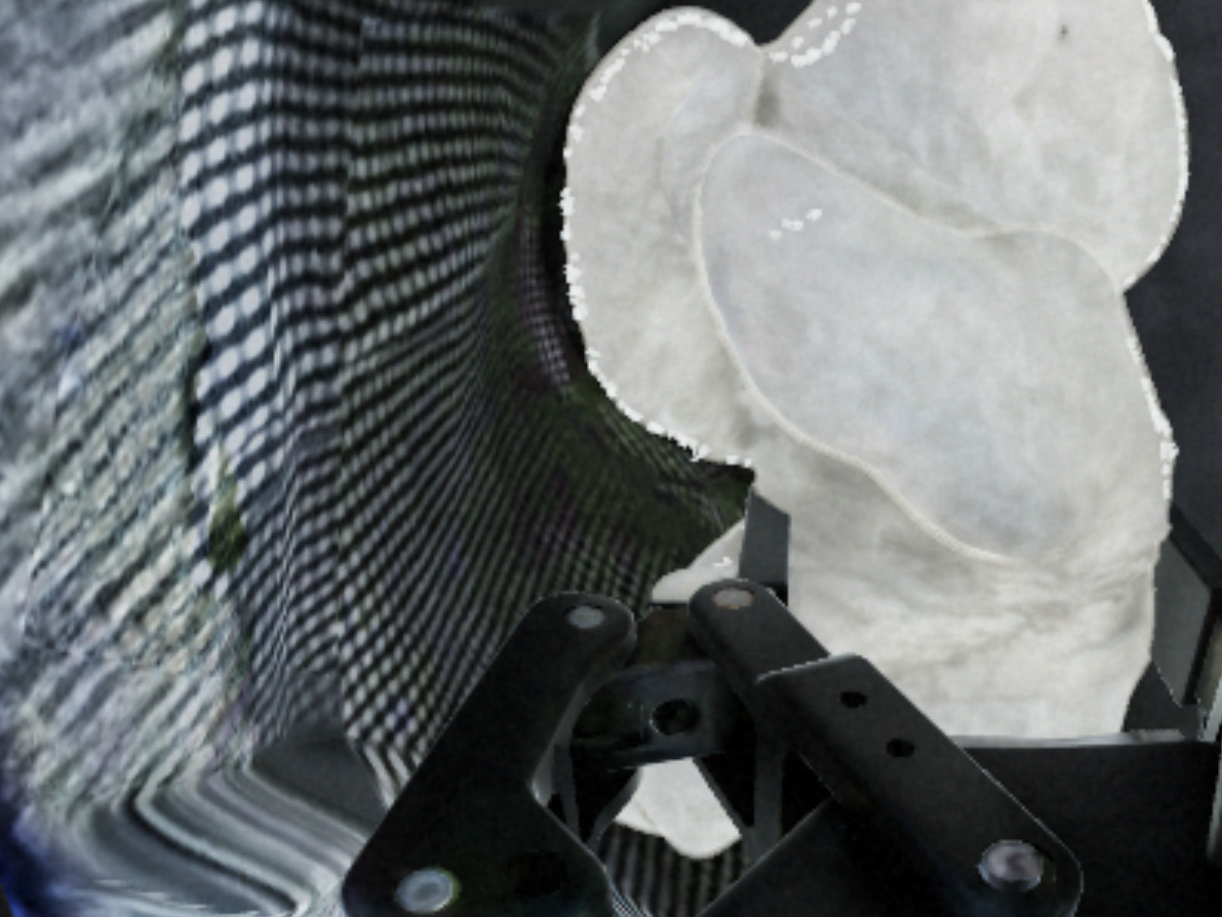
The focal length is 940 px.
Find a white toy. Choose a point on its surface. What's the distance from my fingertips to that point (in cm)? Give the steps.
Where the fingertips would meet: pixel (957, 528), depth ≈ 17.0 cm
White toy: pixel (943, 484), depth ≈ 10.5 cm
Ahead = object depth − fingertip depth = 10.5 − 17.0 = -6.5 cm
Right of the fingertips ≈ -1.6 cm
Down from the fingertips ≈ -1.0 cm
Straight-line distance = √(ahead² + right² + down²) = √((-6.5)² + (-1.6)² + (-1.0)²) = 6.8 cm
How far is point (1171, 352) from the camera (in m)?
0.387
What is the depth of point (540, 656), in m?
0.106
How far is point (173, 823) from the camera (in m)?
0.125
